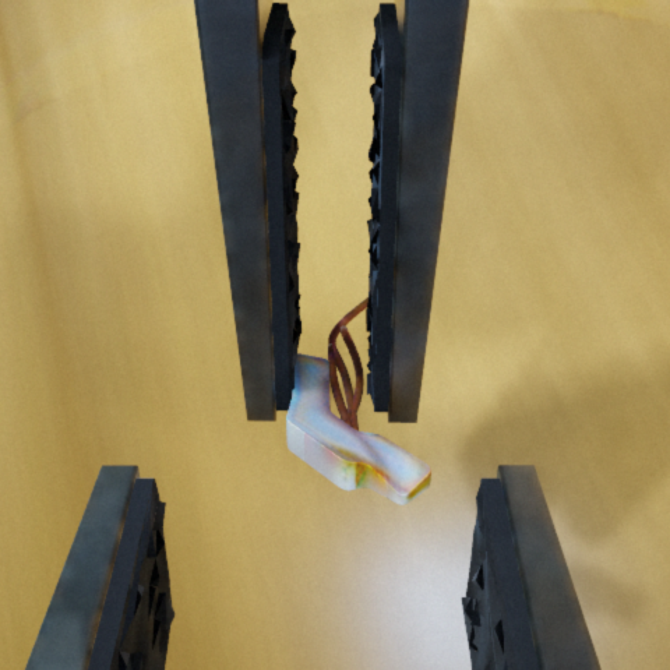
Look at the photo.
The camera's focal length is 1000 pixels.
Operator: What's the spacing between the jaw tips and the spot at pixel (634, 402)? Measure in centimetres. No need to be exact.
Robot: 11 centimetres away.
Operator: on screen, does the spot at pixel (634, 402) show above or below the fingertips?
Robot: The spot at pixel (634, 402) appears above the fingertips in the picture.
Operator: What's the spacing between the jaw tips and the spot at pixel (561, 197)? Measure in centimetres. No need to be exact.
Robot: 13 centimetres away.
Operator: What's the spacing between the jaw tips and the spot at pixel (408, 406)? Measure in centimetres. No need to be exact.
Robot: 3 centimetres away.
